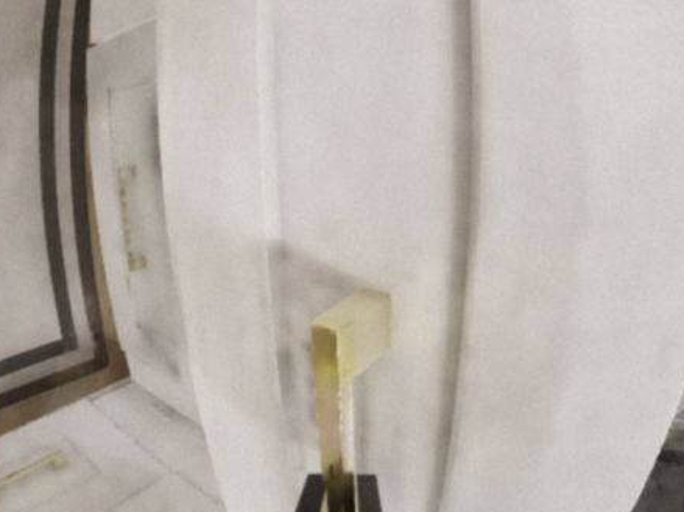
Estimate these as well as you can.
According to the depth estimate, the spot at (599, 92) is eight centimetres from the camera.
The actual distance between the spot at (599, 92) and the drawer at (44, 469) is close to seventy-four centimetres.
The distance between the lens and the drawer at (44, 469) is fifty centimetres.
